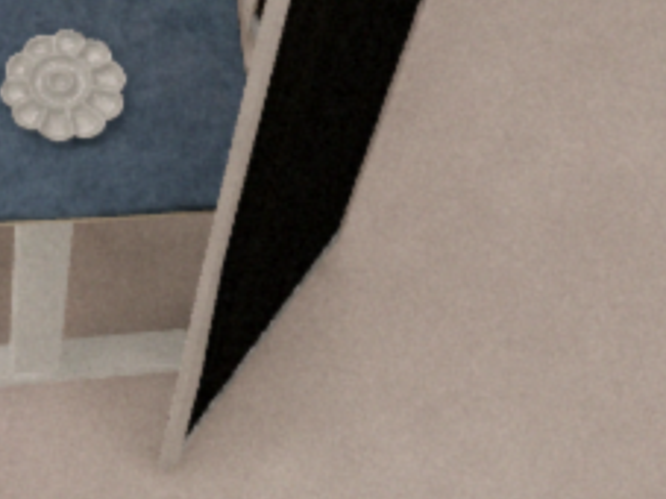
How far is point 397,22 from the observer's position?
2890 mm

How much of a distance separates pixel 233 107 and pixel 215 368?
20.11 inches

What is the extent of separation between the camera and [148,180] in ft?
9.523

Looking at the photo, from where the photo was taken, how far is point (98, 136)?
2.920m

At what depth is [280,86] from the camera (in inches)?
96.09

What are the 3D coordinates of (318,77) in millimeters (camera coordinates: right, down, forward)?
(-18, -217, 2618)

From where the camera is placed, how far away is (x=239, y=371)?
3.544m

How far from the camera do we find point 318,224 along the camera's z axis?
3388 mm

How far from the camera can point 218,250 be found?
2.711 m

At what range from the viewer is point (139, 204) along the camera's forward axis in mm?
2885

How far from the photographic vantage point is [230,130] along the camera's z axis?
295.7 cm

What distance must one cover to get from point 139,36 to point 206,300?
1.385ft

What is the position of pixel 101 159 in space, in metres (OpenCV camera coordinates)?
(-0.326, -0.126, 2.905)

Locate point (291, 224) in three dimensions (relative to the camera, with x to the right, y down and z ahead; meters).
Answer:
(-0.062, -0.038, 3.131)
